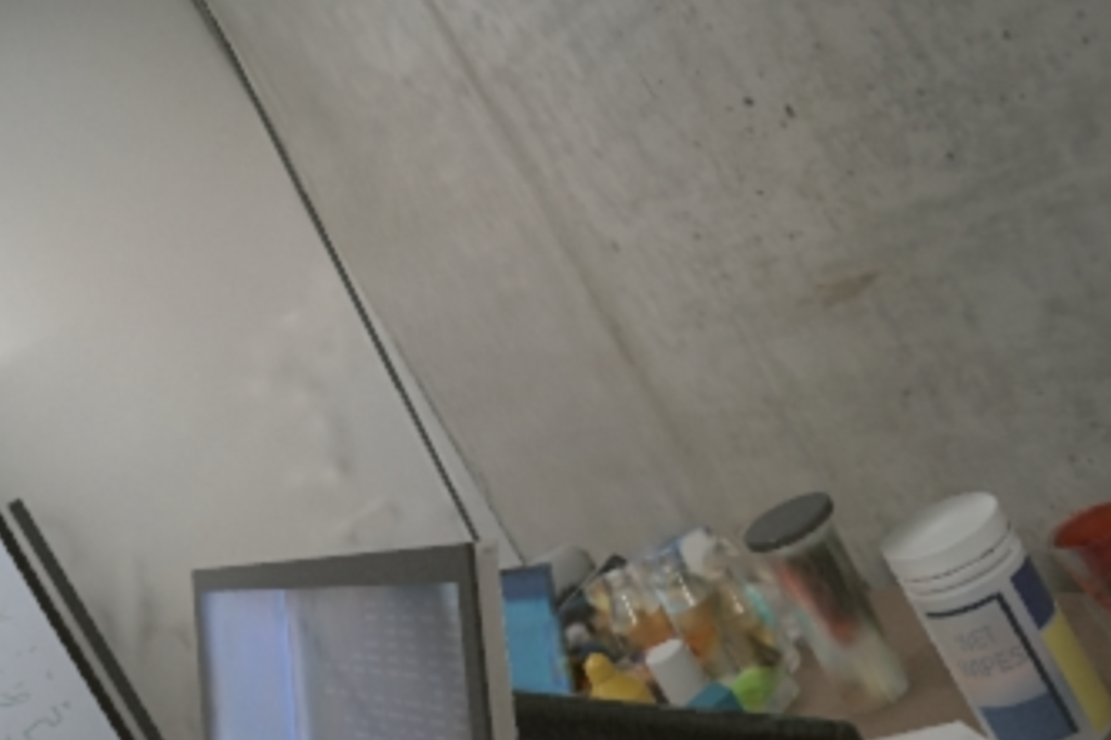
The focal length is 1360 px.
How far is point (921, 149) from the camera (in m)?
1.262
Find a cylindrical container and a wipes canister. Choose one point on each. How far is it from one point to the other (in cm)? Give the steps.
Cylindrical container: at (861, 661), depth ≈ 135.7 cm
Wipes canister: at (992, 651), depth ≈ 111.9 cm
Difference in the image plane ≈ 7.6 cm
Depth difference = 135.7 - 111.9 = 23.8 cm
Straight-line distance = sqrt(difference in the image plane^2 + depth difference^2) = sqrt(7.6^2 + 23.8^2) = 25.0 cm
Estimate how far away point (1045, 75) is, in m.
1.109
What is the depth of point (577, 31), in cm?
163.8
